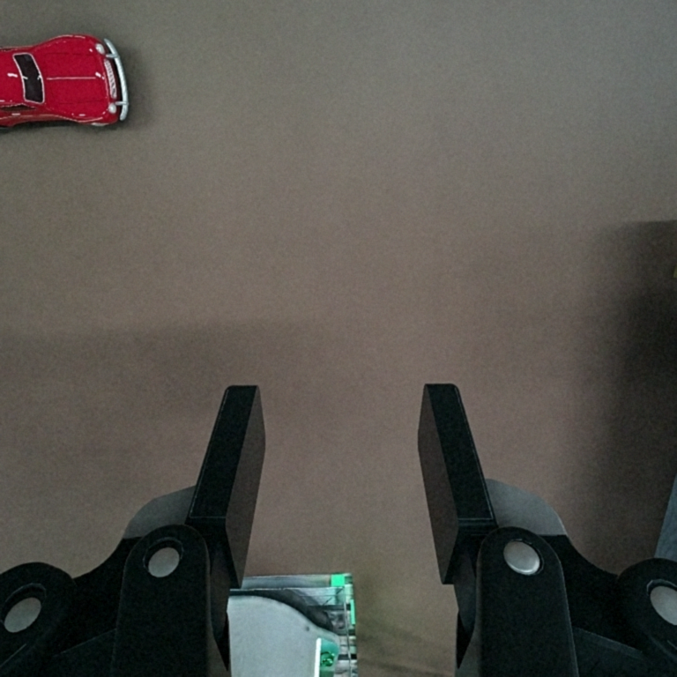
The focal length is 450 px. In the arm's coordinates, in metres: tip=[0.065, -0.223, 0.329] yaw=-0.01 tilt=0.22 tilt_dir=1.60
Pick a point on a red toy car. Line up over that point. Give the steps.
Red toy car: pixel (61, 77)
Spot straight below the gripper: (343, 242)
Offset right in the image ≈ -0.163 m
Offset up in the image ≈ 0.101 m
Image right, in the arm's axes = (cos(yaw), sin(yaw)) = (cos(-0.01), sin(-0.01)) = (1.000, -0.010)
Image up, in the arm's axes = (-sin(yaw), cos(yaw)) = (0.010, 1.000)
Move = offset right × image right + offset up × image up = -0.163 × (1.000, -0.010) + 0.101 × (0.010, 1.000) = (-0.162, 0.103) m
New position = tip + move = (0.065, -0.223) + (-0.162, 0.103) = (-0.097, -0.120) m
Distance to move = √((-0.162)² + 0.103²) = 0.192 m
Lined up before the move (within 0.02 m)? 0.192 ≥ 0.02, so no
